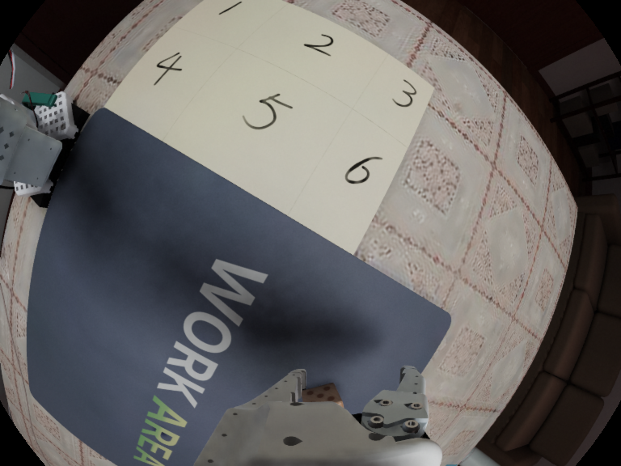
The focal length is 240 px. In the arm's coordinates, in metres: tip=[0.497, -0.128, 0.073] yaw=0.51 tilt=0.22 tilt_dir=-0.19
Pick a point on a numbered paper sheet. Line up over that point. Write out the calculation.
Numbered paper sheet: at (247, 91)
Going straight down, the gripper lands at: (314, 342)
Offset right in the picture ≈ -0.054 m
Offset up in the picture ≈ 0.197 m
Picture right, in the arm's axes = (cos(yaw), sin(yaw)) = (cos(0.51), sin(0.51)) = (0.873, 0.488)
Picture up, in the arm's axes = (-sin(yaw), cos(yaw)) = (-0.488, 0.873)
Move = offset right * picture right + offset up * picture up = -0.054 * (0.873, 0.488) + 0.197 * (-0.488, 0.873) = (-0.143, 0.146) m
Target = tip + move = (0.497, -0.128) + (-0.143, 0.146) = (0.354, 0.018) m
Distance to move = sqrt((-0.143)^2 + 0.146^2) = 0.204 m
Already lined up (within 0.02 m)? 0.204 >= 0.02, so no
